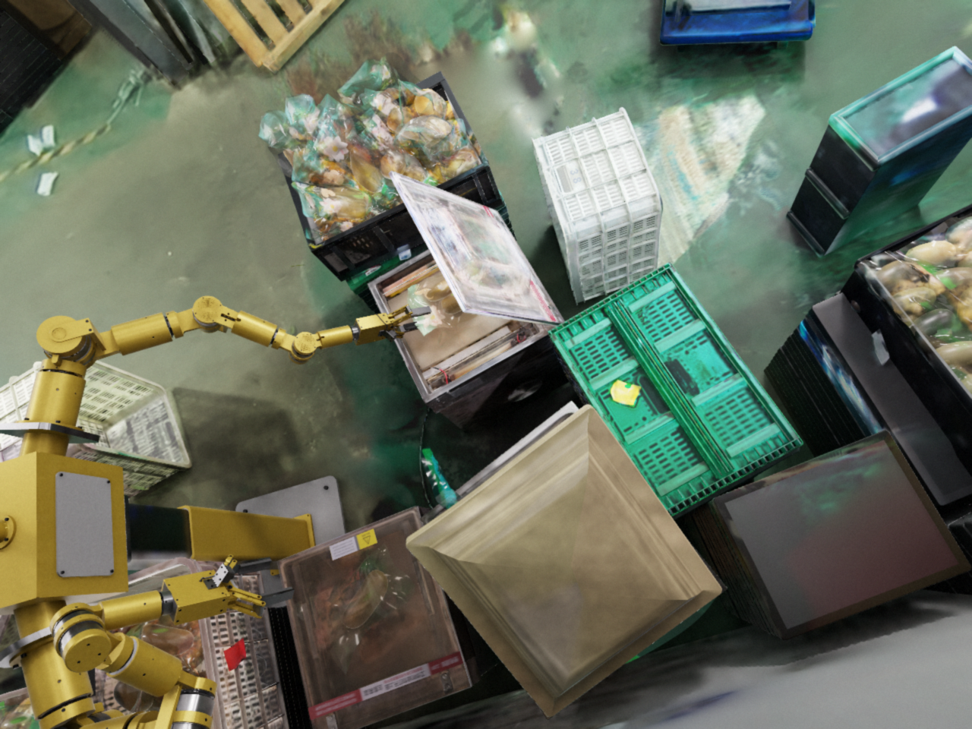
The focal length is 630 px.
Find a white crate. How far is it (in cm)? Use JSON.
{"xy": [594, 167], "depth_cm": 204.3}
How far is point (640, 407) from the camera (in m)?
1.687
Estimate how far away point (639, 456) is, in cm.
165.1
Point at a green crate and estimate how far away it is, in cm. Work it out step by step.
Position in the image: (656, 346)
Edge pixels: (606, 297), (737, 479)
Size in pixels = sqrt((737 - 606)^2 + (479 - 297)^2) = 224 px
Physical size ≈ 59.8 cm
Distance from the camera = focal length * physical size / size in pixels = 630 * 59.8 / 224 = 168.2 cm
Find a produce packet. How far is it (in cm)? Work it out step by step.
Position in the image: (437, 128)
Edge pixels: (420, 149), (435, 115)
Size in pixels = sqrt((435 - 420)^2 + (149 - 115)^2) = 37 px
Physical size ≈ 10.9 cm
Distance from the camera = focal length * physical size / size in pixels = 630 * 10.9 / 37 = 185.6 cm
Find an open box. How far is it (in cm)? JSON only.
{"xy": [480, 288], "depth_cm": 159.3}
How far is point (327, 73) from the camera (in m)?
3.179
